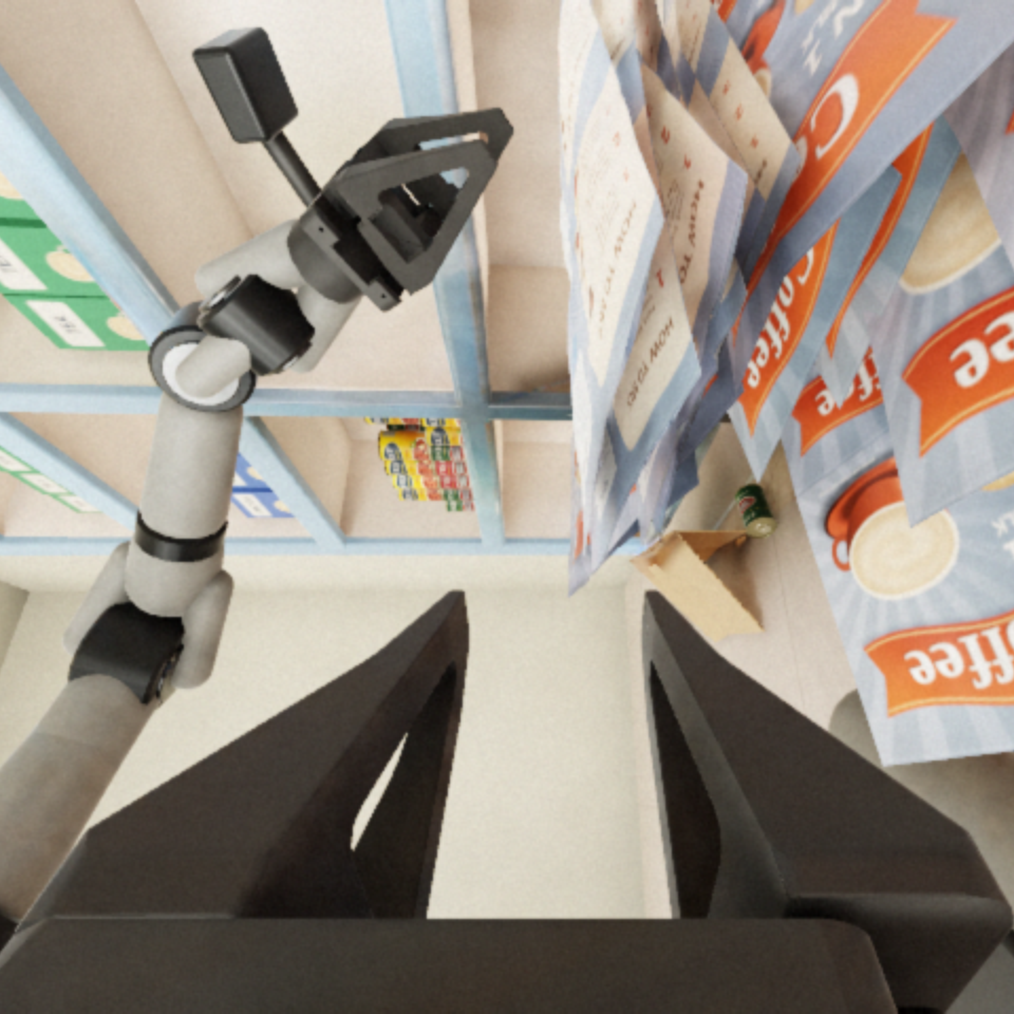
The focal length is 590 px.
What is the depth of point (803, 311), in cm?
21.4
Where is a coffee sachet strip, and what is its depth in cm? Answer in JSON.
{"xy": [596, 210], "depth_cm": 16.1}
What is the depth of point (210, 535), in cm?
49.0
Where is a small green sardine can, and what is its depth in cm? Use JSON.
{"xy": [753, 495], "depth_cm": 105.0}
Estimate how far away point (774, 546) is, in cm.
103.9
